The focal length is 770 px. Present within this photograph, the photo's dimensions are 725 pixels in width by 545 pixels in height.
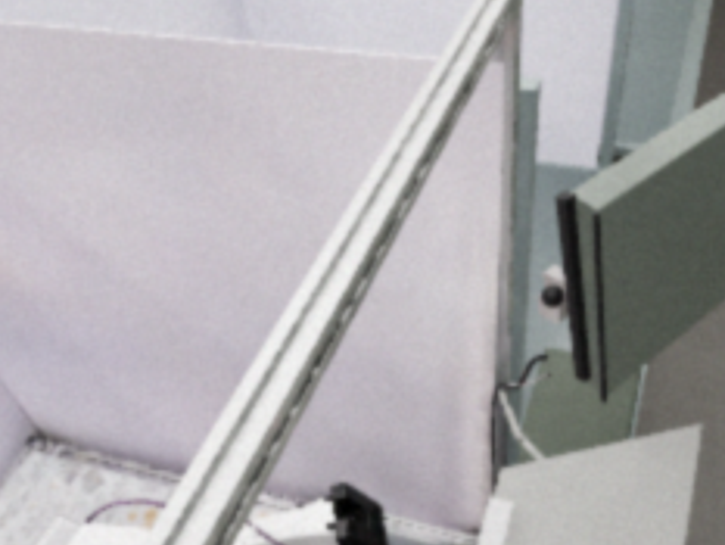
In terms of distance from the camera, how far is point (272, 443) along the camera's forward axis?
432 millimetres

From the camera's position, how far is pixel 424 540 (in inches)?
56.67

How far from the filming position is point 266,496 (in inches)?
63.24

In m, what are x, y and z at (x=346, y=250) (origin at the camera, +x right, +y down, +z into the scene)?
(-0.009, -0.006, 0.534)

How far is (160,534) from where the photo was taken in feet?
1.213

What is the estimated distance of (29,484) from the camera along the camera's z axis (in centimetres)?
166.0

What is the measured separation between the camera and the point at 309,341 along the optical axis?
1.508ft

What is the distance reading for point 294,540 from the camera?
105.4 cm

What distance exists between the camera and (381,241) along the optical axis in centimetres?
55.9

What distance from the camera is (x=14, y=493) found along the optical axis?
5.399 ft

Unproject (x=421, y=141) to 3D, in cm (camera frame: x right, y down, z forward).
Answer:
(4.7, -8.9, 60.9)
